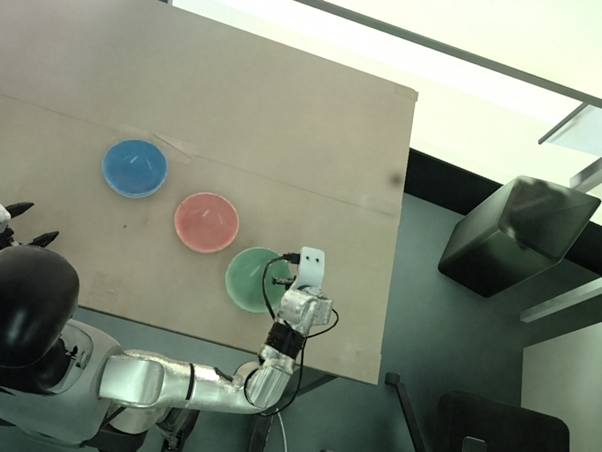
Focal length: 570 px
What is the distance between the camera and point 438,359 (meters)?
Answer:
2.10 metres
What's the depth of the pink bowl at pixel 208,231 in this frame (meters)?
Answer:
1.24 metres
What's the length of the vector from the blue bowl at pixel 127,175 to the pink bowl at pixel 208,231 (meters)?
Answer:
0.22 metres
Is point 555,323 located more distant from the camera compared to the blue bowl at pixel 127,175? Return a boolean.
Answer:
True
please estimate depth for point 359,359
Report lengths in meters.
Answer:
1.21 metres
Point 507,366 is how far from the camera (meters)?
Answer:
2.15 metres
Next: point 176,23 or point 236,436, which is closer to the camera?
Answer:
Point 176,23
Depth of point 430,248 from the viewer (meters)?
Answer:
2.28 metres
